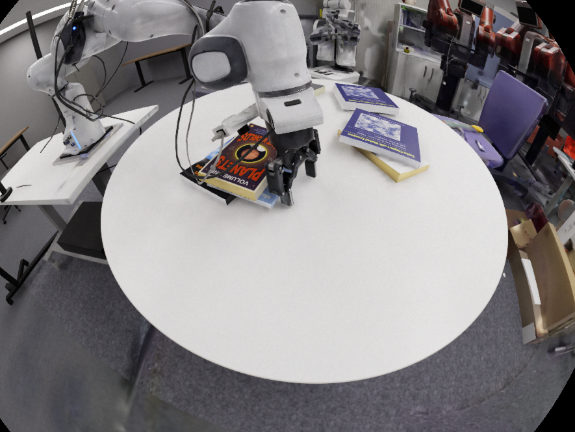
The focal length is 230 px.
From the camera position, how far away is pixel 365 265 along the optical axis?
346 millimetres

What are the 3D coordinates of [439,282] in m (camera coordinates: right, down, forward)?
(0.255, 0.107, 0.318)

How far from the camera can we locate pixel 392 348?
25.8cm

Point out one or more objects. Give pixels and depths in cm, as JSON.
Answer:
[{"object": "dark blue book", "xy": [389, 138], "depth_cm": 53.2}, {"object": "purple chair", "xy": [512, 130], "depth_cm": 86.1}]

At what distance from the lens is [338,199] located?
444mm

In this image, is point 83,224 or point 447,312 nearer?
point 447,312

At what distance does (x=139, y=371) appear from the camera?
75.9 cm

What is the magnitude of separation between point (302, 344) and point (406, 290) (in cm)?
17.8

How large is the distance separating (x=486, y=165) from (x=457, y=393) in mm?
1189

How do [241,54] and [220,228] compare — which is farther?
[220,228]

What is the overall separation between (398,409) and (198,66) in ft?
4.191

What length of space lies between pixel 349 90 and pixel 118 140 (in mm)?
874

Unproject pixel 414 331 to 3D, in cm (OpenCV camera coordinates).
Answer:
(18.5, 16.3, 27.0)

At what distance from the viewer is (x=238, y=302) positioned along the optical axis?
308 mm

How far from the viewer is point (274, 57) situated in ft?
0.775

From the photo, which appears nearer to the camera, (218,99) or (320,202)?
(320,202)

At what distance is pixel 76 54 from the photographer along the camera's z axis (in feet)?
0.827

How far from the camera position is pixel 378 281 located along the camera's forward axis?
1.074ft
